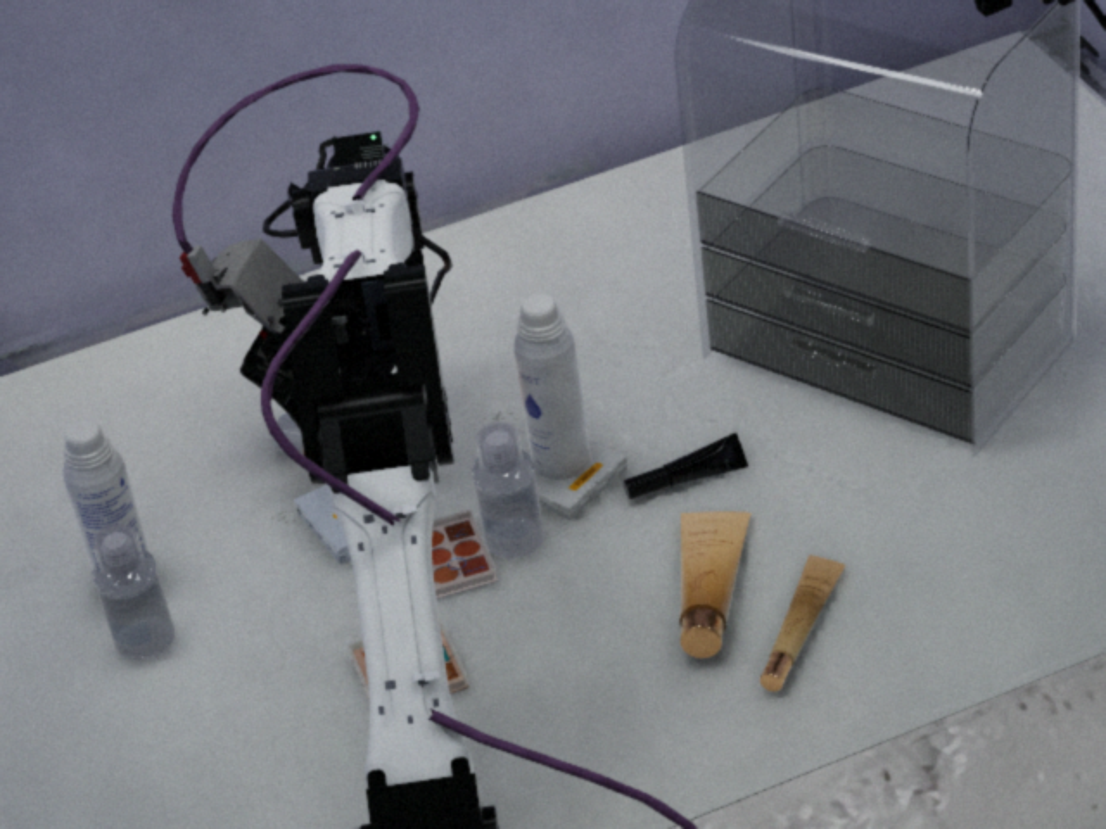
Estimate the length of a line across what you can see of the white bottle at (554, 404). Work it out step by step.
Real size ~ 4.4 cm
Edge pixels: (523, 409), (582, 400)
Size in pixels = sqrt((582 - 523)**2 + (409 - 400)**2) = 60 px
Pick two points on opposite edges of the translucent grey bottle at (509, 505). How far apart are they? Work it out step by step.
Real size ~ 4.4 cm
Edge pixels: (478, 511), (538, 500)
Size in pixels = sqrt((538 - 478)**2 + (511 - 500)**2) = 61 px
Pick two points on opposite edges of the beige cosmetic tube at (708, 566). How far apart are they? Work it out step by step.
Real size ~ 4.3 cm
Edge pixels: (680, 561), (737, 573)
Size in pixels = sqrt((737 - 680)**2 + (573 - 561)**2) = 58 px
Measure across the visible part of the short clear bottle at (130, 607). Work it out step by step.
Real size ~ 4.4 cm
Edge pixels: (105, 615), (165, 597)
Size in pixels = sqrt((165 - 105)**2 + (615 - 597)**2) = 63 px
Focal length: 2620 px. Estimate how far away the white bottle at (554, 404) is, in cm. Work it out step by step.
Distance = focal length * real size / size in pixels = 2620 * 4.4 / 60 = 192.1 cm
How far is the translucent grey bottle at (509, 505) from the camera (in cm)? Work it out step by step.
Distance = focal length * real size / size in pixels = 2620 * 4.4 / 61 = 189.0 cm
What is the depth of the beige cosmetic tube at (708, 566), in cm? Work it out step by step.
Distance = focal length * real size / size in pixels = 2620 * 4.3 / 58 = 194.2 cm
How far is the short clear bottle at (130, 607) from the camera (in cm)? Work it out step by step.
Distance = focal length * real size / size in pixels = 2620 * 4.4 / 63 = 183.0 cm
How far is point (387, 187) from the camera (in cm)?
178.5
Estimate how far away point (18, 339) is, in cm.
218.7
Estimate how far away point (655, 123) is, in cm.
231.2
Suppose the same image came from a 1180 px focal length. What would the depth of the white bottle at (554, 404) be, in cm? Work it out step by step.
Distance = focal length * real size / size in pixels = 1180 * 4.4 / 60 = 86.5 cm
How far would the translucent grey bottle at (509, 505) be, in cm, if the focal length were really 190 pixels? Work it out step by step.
Distance = focal length * real size / size in pixels = 190 * 4.4 / 61 = 13.7 cm
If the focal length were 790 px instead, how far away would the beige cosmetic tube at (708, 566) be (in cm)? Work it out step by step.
Distance = focal length * real size / size in pixels = 790 * 4.3 / 58 = 58.6 cm
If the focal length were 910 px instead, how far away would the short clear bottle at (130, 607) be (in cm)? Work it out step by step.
Distance = focal length * real size / size in pixels = 910 * 4.4 / 63 = 63.6 cm
